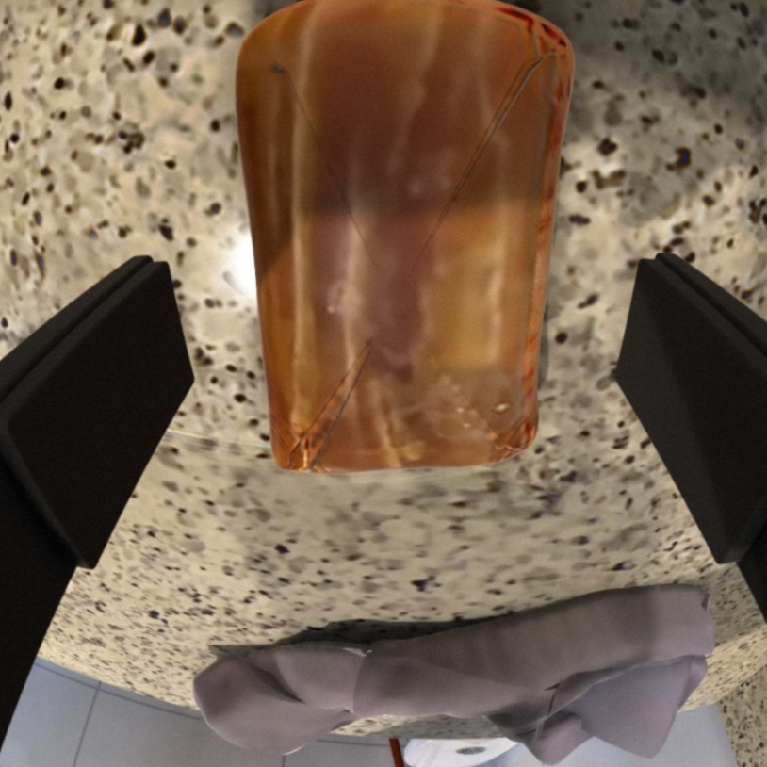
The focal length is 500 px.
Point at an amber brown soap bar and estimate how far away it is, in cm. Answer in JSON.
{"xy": [394, 353], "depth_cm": 9.5}
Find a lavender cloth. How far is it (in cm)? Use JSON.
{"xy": [499, 665], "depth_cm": 17.5}
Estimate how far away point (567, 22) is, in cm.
9.1
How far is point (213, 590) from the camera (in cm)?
18.1
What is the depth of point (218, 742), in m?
0.88
